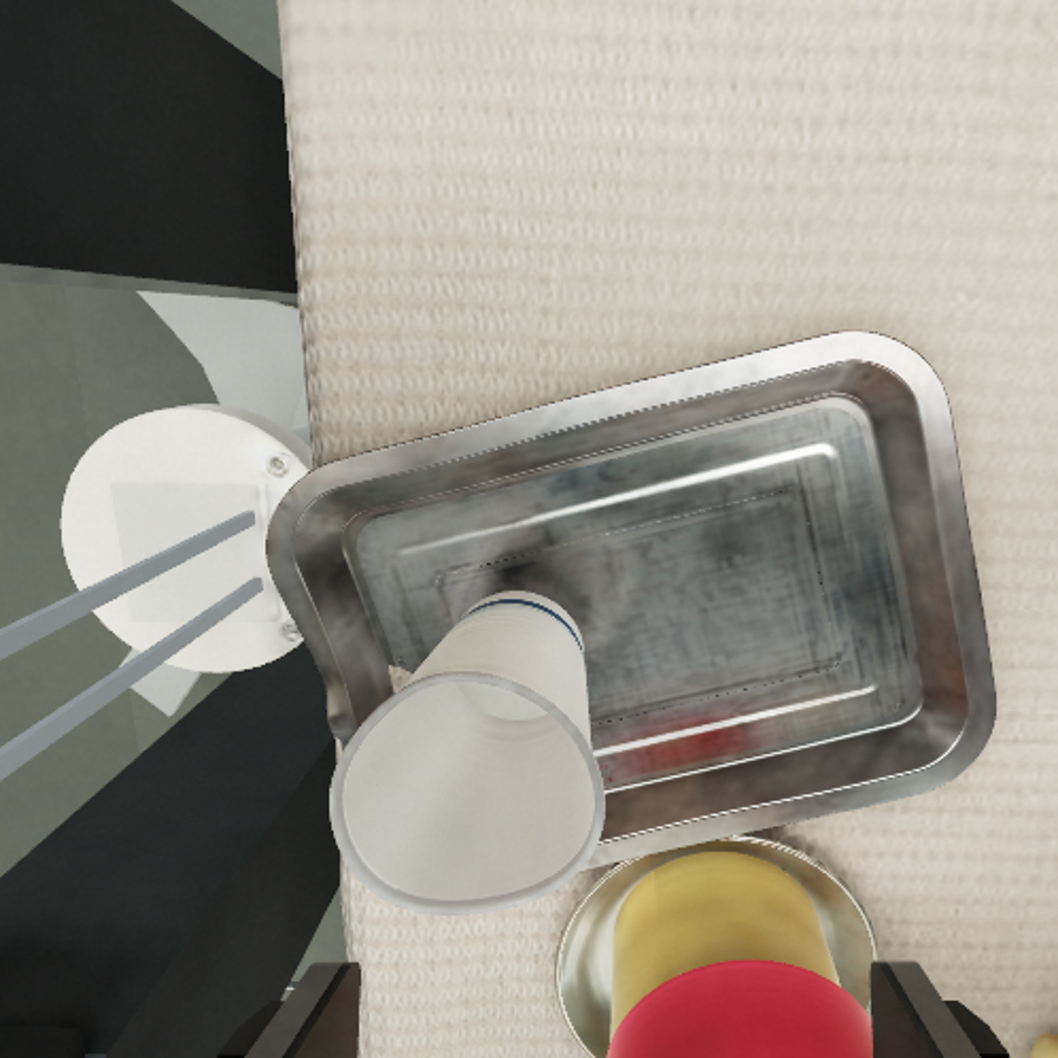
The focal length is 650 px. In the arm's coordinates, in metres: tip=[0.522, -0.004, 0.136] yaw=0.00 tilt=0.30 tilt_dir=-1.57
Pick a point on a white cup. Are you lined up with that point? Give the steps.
White cup: pixel (496, 697)
Spot straight below the gripper: (621, 618)
Offset right in the picture ≈ -0.050 m
Offset up in the picture ≈ -0.030 m
Picture right, in the arm's axes = (cos(yaw), sin(yaw)) = (cos(0.00), sin(0.00)) = (1.000, 0.000)
Picture up, in the arm's axes = (-sin(yaw), cos(yaw)) = (0.000, 1.000)
Move = offset right × picture right + offset up × picture up = -0.050 × (1.000, 0.000) + (-0.030) × (0.000, 1.000) = (-0.050, -0.030) m
Target = tip + move = (0.522, -0.004) + (-0.050, -0.030) = (0.472, -0.034) m
Length of the move = √((-0.050)² + (-0.030)²) = 0.058 m
Lined up (within 0.02 m)? 0.058 ≥ 0.02, so no
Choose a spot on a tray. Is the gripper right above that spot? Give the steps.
Tray: pixel (746, 619)
Spot straight below the gripper: (621, 618)
Offset right in the picture ≈ 0.050 m
Offset up in the picture ≈ -0.001 m
Picture right, in the arm's axes = (cos(yaw), sin(yaw)) = (cos(0.00), sin(0.00)) = (1.000, 0.000)
Picture up, in the arm's axes = (-sin(yaw), cos(yaw)) = (0.000, 1.000)
Move = offset right × picture right + offset up × picture up = 0.050 × (1.000, 0.000) + (-0.001) × (0.000, 1.000) = (0.050, -0.001) m
Target = tip + move = (0.522, -0.004) + (0.050, -0.001) = (0.572, -0.005) m
Length of the move = √(0.050² + (-0.001)²) = 0.050 m
Lined up (within 0.02 m)? 0.050 ≥ 0.02, so no
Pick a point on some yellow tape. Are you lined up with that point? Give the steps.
Yellow tape: pixel (689, 895)
Spot straight below the gripper: (621, 618)
Offset right in the picture ≈ 0.027 m
Offset up in the picture ≈ -0.109 m
Picture right, in the arm's axes = (cos(yaw), sin(yaw)) = (cos(0.00), sin(0.00)) = (1.000, 0.000)
Picture up, in the arm's axes = (-sin(yaw), cos(yaw)) = (0.000, 1.000)
Move = offset right × picture right + offset up × picture up = 0.027 × (1.000, 0.000) + (-0.109) × (0.000, 1.000) = (0.027, -0.109) m
Target = tip + move = (0.522, -0.004) + (0.027, -0.109) = (0.549, -0.113) m
Length of the move = √(0.027² + (-0.109)²) = 0.112 m
Lined up (within 0.02 m)? 0.112 ≥ 0.02, so no
